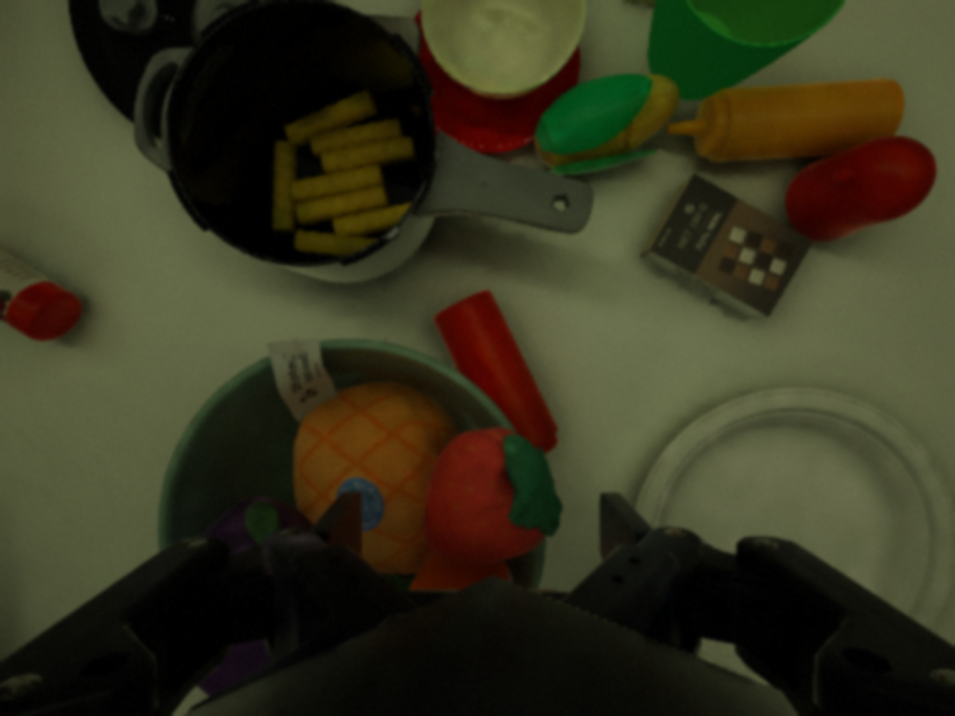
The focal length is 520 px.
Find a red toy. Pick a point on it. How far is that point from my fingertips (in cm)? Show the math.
Where the fingertips would meet: pixel (481, 515), depth ≈ 17.6 cm
Red toy: pixel (873, 166), depth ≈ 23.9 cm
Forward = object depth − fingertip depth = 23.9 − 17.6 = 6.3 cm
Right of the fingertips ≈ 18.2 cm
Down from the fingertips ≈ -14.2 cm
Total distance = √(forward² + right² + down²) = √(6.3² + 18.2² + (-14.2)²) = 23.9 cm
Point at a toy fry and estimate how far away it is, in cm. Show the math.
Location: (353, 110)
Opposite edges: (287, 139), (372, 100)
Apparent size = √((372 − 287)² + (139 − 100)²) = 94 px
Real size ≈ 5.3 cm
Depth = focal length × real size ÷ apparent size = 520 × 5.3 ÷ 94 = 29.3 cm
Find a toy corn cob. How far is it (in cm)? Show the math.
Location: (622, 114)
Opposite edges: (535, 136), (674, 108)
Apparent size = √((674 − 535)² + (136 − 108)²) = 142 px
Real size ≈ 7.4 cm
Depth = focal length × real size ÷ apparent size = 520 × 7.4 ÷ 142 = 27.1 cm
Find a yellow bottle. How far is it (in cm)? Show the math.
Location: (782, 125)
Opposite edges: (783, 85), (788, 158)
Apparent size = √((788 − 783)² + (158 − 85)²) = 73 px
Real size ≈ 3.6 cm
Depth = focal length × real size ÷ apparent size = 520 × 3.6 ÷ 73 = 25.6 cm
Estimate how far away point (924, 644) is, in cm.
7.7
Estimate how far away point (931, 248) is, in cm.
29.5
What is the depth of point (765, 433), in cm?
30.0
